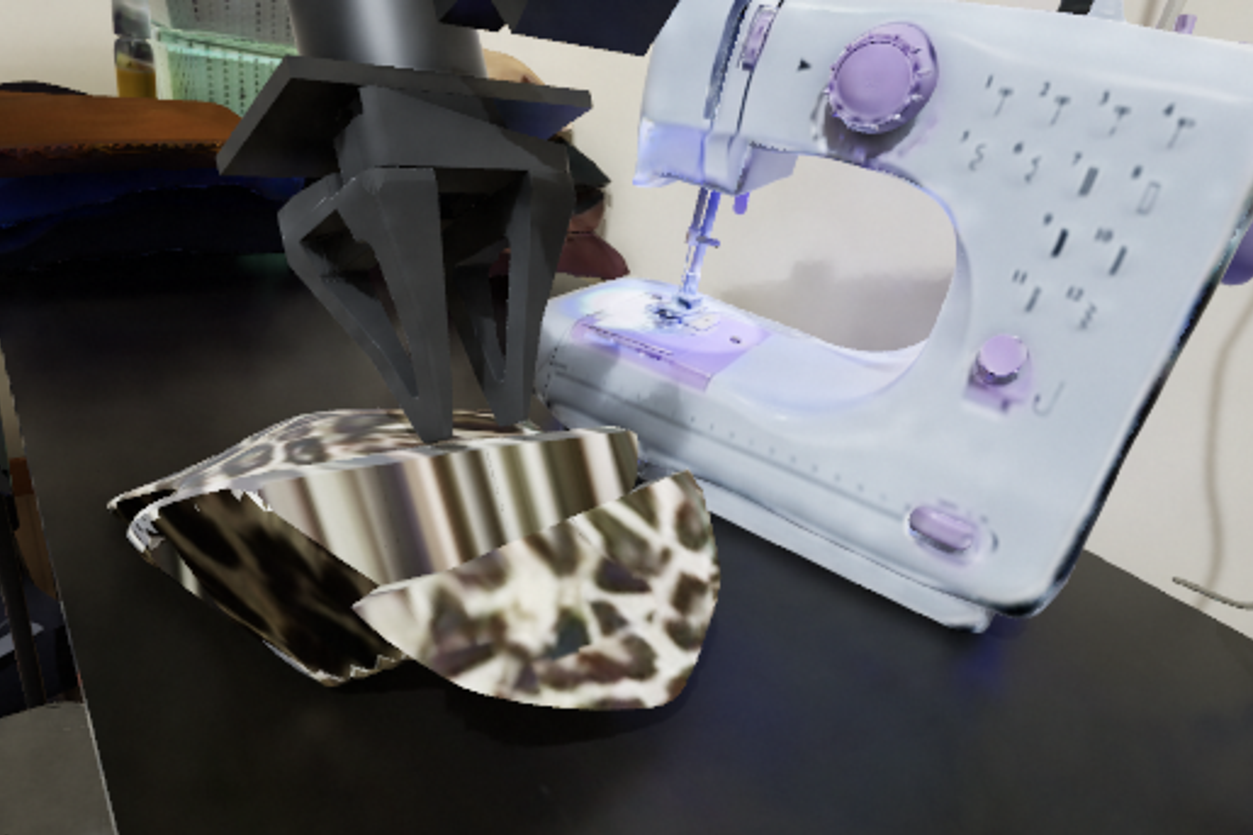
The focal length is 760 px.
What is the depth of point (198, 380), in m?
0.42
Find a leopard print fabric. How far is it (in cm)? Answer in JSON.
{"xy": [485, 522], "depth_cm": 23.9}
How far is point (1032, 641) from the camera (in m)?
0.34
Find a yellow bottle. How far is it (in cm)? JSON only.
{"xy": [135, 64], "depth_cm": 80.6}
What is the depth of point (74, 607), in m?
0.27
